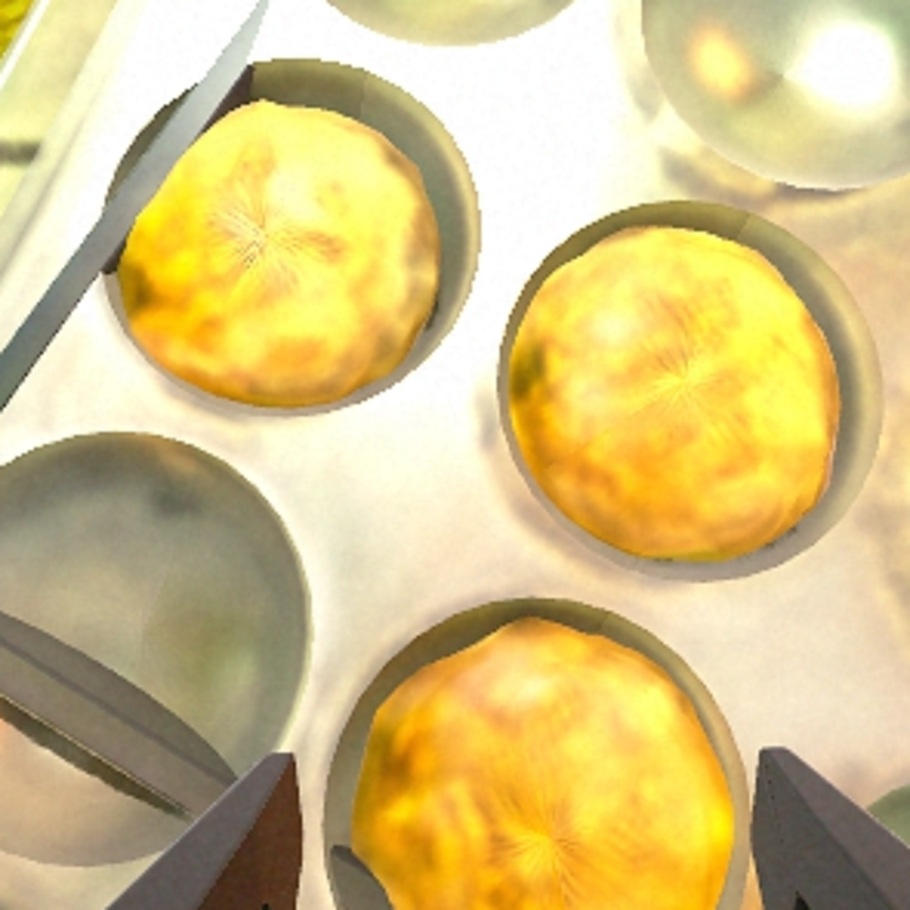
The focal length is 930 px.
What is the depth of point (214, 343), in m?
0.151
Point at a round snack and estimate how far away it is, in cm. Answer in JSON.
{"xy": [544, 717], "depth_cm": 14.0}
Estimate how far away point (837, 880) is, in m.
0.080
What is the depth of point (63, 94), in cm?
16.1
